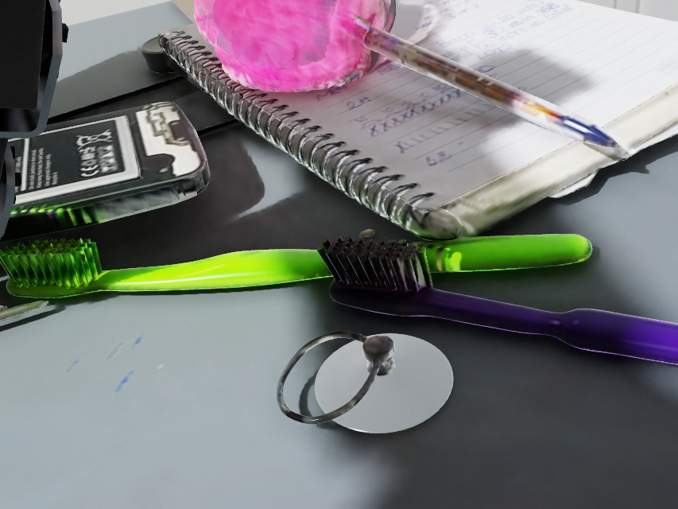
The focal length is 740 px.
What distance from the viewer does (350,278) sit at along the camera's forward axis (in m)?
0.203

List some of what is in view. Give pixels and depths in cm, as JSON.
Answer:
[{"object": "black open phone", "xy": [156, 137], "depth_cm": 26.8}, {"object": "purple brush", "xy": [395, 281], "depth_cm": 19.8}, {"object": "green toothbrush", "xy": [75, 258], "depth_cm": 22.3}, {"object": "disc", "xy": [379, 398], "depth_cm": 17.3}, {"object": "pink round-headed stick", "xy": [347, 40], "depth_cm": 27.8}]

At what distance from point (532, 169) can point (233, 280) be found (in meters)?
0.098

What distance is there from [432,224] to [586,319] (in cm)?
5.4

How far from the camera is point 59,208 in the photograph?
0.232m

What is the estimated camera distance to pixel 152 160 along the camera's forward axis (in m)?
0.253

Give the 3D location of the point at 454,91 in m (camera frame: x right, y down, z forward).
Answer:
(0.043, -0.061, 0.275)

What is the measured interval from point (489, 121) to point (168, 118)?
119 mm

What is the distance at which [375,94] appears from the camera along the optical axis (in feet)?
0.927

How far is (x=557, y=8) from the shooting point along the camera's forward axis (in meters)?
0.321

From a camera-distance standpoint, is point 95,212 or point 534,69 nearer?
point 95,212

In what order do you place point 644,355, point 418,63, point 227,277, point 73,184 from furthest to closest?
point 418,63 → point 73,184 → point 227,277 → point 644,355

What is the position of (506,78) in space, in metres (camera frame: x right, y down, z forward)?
(0.063, -0.066, 0.277)

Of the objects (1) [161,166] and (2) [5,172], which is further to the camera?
(1) [161,166]

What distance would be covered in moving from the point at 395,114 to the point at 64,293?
5.05 inches

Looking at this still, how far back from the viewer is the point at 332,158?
25.0 cm

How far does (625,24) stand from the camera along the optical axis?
296 millimetres

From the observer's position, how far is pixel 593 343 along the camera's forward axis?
0.579ft
